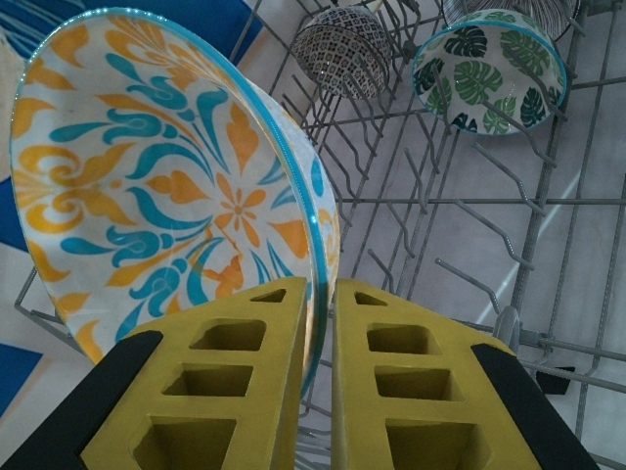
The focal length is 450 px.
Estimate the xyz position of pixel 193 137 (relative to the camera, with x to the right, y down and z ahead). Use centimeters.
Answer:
(-4.2, -3.4, 15.9)

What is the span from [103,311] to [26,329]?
53.4cm

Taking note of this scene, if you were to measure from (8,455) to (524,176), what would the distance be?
76.8 cm

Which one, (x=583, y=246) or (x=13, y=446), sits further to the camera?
(x=13, y=446)

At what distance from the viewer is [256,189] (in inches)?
6.04

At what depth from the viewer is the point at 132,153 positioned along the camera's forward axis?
0.162 meters

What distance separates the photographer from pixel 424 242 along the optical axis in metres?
0.406

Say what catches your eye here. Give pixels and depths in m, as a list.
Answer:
- grey wire dish rack (505, 329): 0.127 m

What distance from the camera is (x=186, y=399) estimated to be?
0.055 metres

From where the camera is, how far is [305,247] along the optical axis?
148 mm

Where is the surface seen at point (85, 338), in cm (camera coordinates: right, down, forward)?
(-8.1, 3.7, 16.0)

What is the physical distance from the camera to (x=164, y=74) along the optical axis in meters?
0.130

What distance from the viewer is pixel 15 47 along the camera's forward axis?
477mm

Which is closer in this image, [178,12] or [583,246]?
[583,246]

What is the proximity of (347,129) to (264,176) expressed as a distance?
48.0 centimetres

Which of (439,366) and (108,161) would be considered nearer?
(439,366)

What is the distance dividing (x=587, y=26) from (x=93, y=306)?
1.633 ft

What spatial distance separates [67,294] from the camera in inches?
6.32
